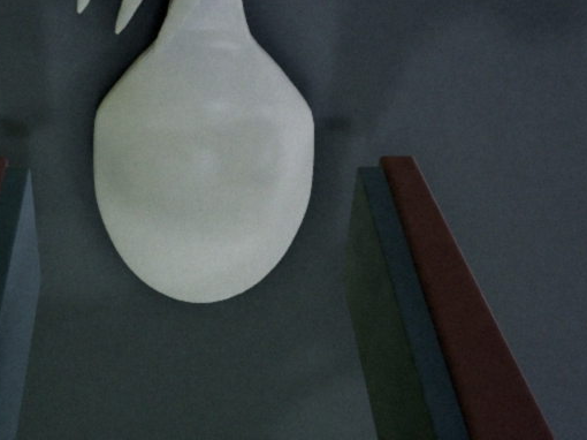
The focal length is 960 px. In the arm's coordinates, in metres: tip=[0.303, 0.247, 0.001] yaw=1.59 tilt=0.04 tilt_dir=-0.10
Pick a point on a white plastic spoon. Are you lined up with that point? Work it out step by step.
White plastic spoon: pixel (175, 198)
Spot straight below the gripper: (191, 169)
Gap right in the image ≈ -0.002 m
Gap up in the image ≈ -0.005 m
Image right, in the arm's axes = (cos(yaw), sin(yaw)) = (cos(1.59), sin(1.59)) = (-0.019, 1.000)
Image up, in the arm's axes = (-sin(yaw), cos(yaw)) = (-1.000, -0.019)
Move = gap right · image right + gap up · image up = -0.002 · (-0.019, 1.000) + (-0.005) · (-1.000, -0.019) = (0.005, -0.002) m
Target = tip + move = (0.303, 0.247) + (0.005, -0.002) = (0.308, 0.245) m
Distance to move = √(0.005² + (-0.002)²) = 0.005 m
Lined up (within 0.02 m)? 0.005 < 0.02, so yes
